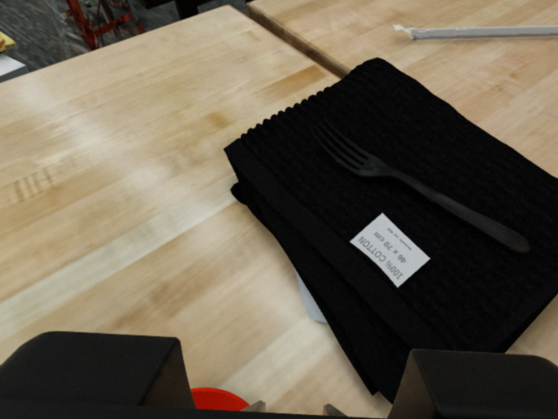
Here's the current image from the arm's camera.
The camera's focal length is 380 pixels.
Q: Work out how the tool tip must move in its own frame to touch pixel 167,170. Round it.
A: Using the gripper's own axes, the move from the fingertips to pixel 167,170 is 12 centimetres to the left, 4 centimetres up and 20 centimetres forward.
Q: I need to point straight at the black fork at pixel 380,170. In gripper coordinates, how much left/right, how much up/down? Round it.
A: You'd move 5 centimetres to the right and 5 centimetres up.
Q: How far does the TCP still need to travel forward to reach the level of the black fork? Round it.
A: 15 centimetres or so.
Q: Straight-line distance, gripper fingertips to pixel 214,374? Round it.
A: About 9 centimetres from pixel 214,374.
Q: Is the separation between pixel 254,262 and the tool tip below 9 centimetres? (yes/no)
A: no
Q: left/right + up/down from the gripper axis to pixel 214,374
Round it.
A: The in-plane displacement from the gripper axis to pixel 214,374 amounts to 5 centimetres to the left and 4 centimetres down.
